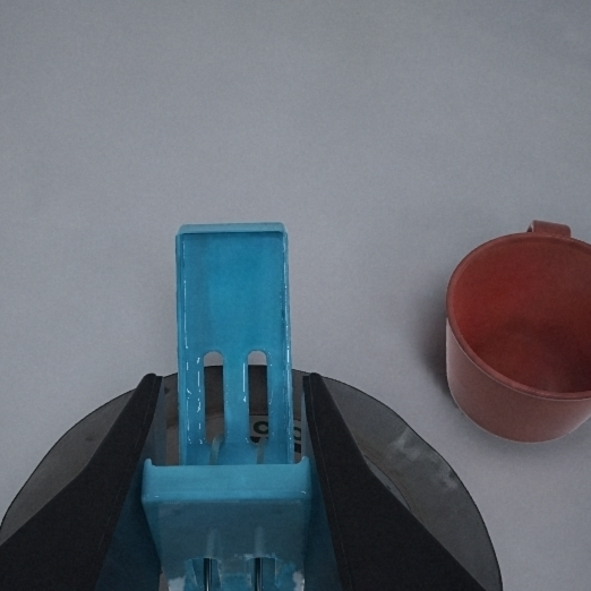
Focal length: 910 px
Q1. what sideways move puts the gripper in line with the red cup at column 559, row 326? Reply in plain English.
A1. The lateral shift required before the jaws line up with the red cup at column 559, row 326 is 99 millimetres right.

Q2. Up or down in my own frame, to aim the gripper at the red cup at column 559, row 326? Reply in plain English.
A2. For pointing at the red cup at column 559, row 326, the required vertical shift in the gripper frame is down.

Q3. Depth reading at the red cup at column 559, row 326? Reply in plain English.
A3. The range from the camera to the red cup at column 559, row 326 is 291 millimetres.

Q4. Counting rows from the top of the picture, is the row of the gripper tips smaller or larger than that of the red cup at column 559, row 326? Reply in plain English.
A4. The row number is larger for the gripper tips.

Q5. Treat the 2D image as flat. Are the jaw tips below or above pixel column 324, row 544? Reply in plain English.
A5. The jaw tips appear above pixel column 324, row 544 in the 2D image.

